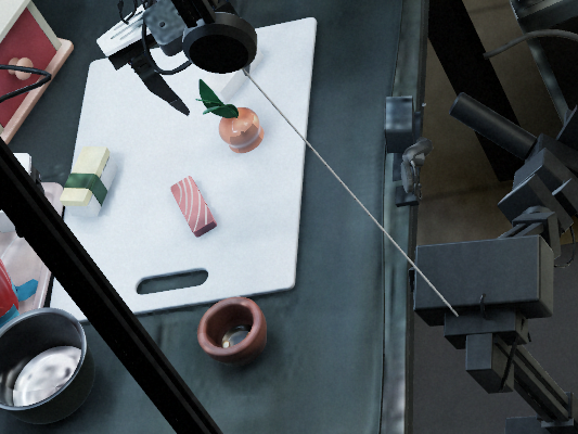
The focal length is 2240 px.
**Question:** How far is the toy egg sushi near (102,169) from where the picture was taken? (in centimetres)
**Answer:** 240 cm

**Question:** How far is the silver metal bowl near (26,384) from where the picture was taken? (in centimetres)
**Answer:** 230 cm

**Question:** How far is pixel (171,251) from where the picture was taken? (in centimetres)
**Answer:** 233 cm

